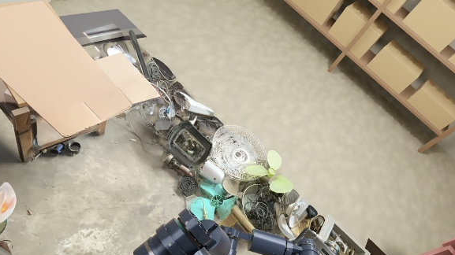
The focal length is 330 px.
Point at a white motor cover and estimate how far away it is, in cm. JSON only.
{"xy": [213, 173], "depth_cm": 204.1}
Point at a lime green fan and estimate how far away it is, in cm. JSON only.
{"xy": [269, 194], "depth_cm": 216.4}
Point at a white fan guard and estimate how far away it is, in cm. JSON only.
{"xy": [226, 150], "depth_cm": 227.8}
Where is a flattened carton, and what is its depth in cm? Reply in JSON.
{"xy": [75, 92], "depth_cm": 155.5}
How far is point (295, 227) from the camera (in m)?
2.132
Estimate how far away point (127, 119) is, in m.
2.121
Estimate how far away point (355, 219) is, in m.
2.457
